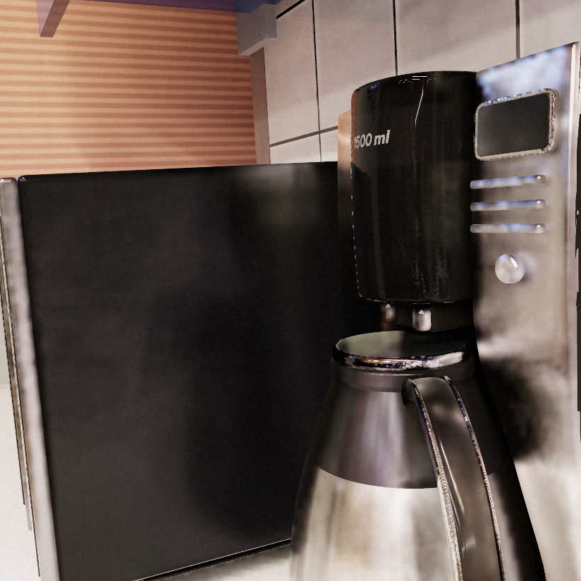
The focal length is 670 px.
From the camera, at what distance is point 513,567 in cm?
35.9

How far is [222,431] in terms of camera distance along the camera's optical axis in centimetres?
51.2

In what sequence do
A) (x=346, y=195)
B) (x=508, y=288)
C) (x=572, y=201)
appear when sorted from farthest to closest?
(x=346, y=195)
(x=508, y=288)
(x=572, y=201)

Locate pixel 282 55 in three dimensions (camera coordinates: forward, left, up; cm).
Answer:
(109.5, 1.3, 38.6)

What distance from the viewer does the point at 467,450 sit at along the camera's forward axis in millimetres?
307

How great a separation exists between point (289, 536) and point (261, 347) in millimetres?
161

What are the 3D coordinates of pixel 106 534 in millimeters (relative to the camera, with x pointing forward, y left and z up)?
(484, 134, -177)

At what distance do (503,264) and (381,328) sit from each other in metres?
0.128

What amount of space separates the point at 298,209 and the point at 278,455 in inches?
7.73

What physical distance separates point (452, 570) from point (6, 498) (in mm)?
583

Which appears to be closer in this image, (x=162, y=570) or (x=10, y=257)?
(x=10, y=257)

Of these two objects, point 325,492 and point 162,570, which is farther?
point 162,570

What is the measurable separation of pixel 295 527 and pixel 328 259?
0.708 ft

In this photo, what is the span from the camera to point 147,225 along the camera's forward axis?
472 mm

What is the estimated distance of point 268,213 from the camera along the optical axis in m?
0.509

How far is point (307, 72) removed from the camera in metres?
1.028

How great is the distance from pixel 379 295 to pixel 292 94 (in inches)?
30.02

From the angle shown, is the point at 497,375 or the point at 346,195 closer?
the point at 497,375

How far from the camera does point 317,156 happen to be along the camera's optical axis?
3.365 feet

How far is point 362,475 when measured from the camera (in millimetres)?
358

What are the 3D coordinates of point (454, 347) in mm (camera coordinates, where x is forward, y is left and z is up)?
(376, -92, -32)

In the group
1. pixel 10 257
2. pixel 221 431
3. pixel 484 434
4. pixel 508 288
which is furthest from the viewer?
pixel 221 431

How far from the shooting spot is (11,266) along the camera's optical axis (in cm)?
43.9
